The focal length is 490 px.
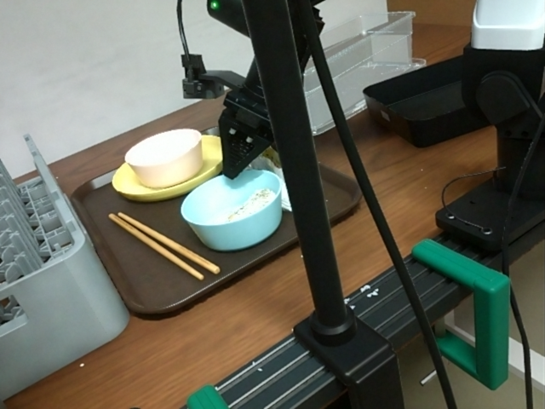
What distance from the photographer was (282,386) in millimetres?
362

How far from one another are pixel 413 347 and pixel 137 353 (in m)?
1.035

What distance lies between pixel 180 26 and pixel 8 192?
0.316 metres

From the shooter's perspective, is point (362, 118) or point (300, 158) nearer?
point (300, 158)

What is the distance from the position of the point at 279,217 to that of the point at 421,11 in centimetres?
86.9

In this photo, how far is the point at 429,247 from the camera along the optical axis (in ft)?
1.419

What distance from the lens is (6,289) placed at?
0.414 meters

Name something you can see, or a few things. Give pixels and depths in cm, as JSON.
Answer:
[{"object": "light blue bowl", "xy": [210, 208], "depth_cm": 61.2}, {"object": "pale pink bowl", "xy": [176, 165], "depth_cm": 70.4}]

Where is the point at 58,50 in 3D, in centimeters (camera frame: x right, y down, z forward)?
(-39.8, -28.5, 91.0)

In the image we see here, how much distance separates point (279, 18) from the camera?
248 millimetres

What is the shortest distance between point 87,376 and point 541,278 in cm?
136.6

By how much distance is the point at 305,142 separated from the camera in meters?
0.284

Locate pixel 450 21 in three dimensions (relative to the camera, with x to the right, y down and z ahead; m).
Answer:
(0.410, -0.422, 1.131)

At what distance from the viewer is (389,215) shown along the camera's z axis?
1.801 feet

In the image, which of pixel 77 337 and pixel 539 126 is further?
pixel 77 337

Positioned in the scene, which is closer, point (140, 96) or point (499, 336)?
point (499, 336)

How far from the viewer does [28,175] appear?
3.080 feet

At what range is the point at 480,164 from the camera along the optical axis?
59.5 cm
